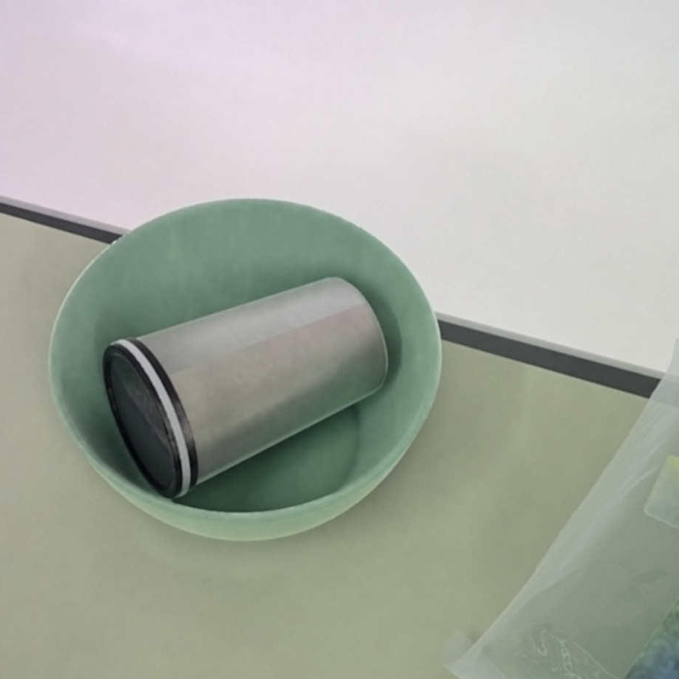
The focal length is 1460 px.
distance camera the surface at [348, 549]
A rough figure will do.
About 52 cm.
depth from camera for the surface at [415, 608]
A rough figure will do.
About 51 cm.
How far is it from the surface at [348, 549] over to the surface at [415, 608]? A rough figure will do.
About 3 cm.
Tell me the distance from the camera to the surface at [25, 536]. A rough figure will do.
About 52 cm.
